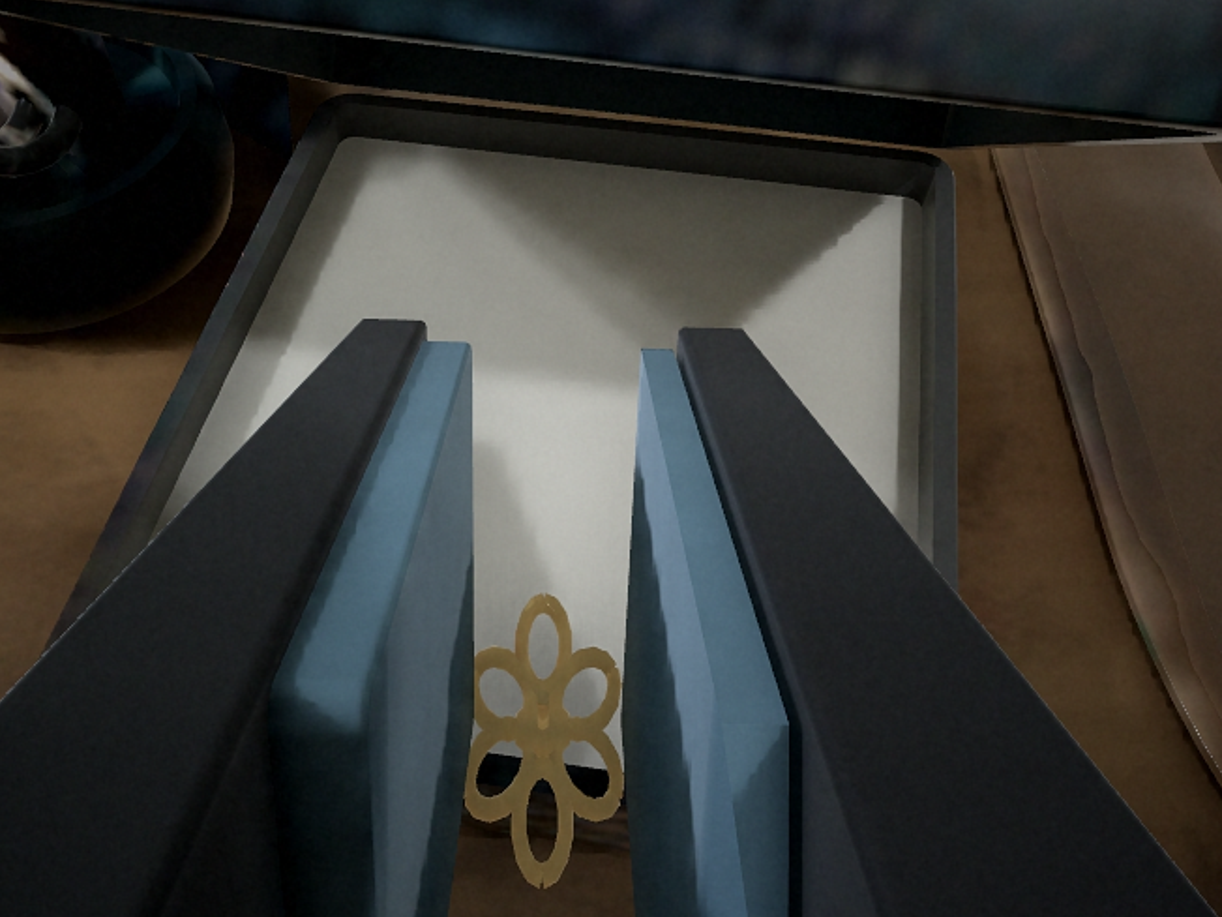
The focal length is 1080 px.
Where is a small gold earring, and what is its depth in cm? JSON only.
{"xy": [533, 726], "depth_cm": 7.5}
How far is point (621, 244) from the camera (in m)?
0.13
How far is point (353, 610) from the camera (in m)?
0.04
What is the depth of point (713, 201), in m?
0.14
